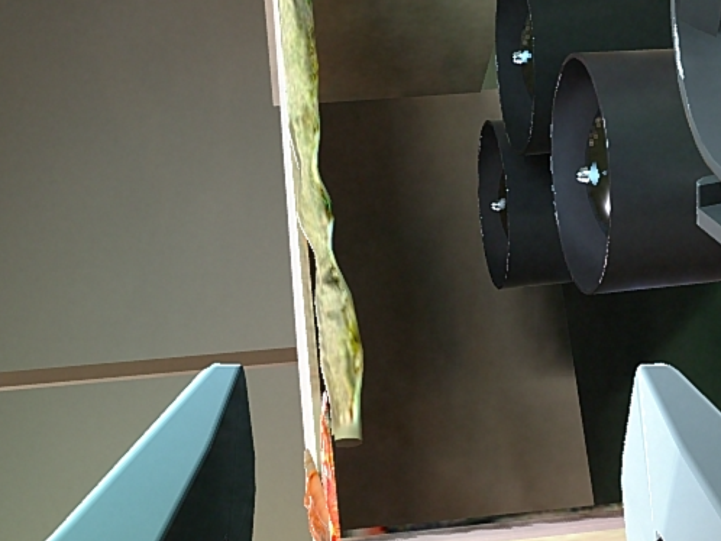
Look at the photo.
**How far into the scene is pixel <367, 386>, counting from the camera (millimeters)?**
approximately 1218 millimeters

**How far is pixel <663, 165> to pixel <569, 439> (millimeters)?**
approximately 657 millimeters

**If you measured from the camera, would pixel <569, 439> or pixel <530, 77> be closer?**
pixel <530, 77>

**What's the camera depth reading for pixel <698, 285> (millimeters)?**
approximately 1035 millimeters

